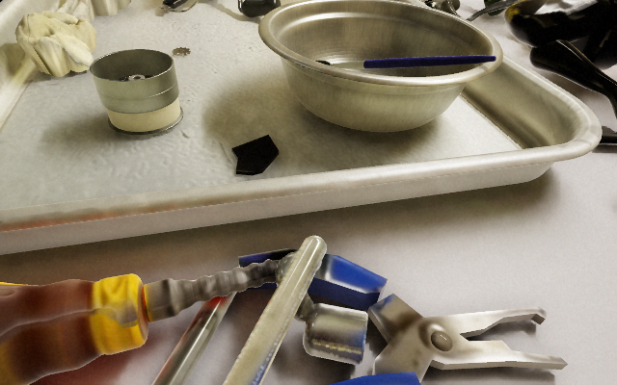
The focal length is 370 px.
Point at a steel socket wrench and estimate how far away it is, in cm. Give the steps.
Position in the image: (337, 322)
Endpoints: (265, 308), (363, 353)
Apparent size = sqrt((363 - 265)^2 + (353 - 308)^2) = 108 px
Physical size: about 3.1 cm
Distance from the camera = focal length * physical size / apparent size = 370 * 3.1 / 108 = 10.6 cm
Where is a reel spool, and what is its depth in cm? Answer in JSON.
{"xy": [139, 97], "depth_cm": 18.2}
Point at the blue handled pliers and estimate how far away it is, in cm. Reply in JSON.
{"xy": [401, 334], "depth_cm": 11.8}
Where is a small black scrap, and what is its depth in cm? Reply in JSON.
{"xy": [258, 158], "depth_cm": 18.5}
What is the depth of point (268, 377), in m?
0.112
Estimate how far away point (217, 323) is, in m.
0.119
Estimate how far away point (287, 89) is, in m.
0.247
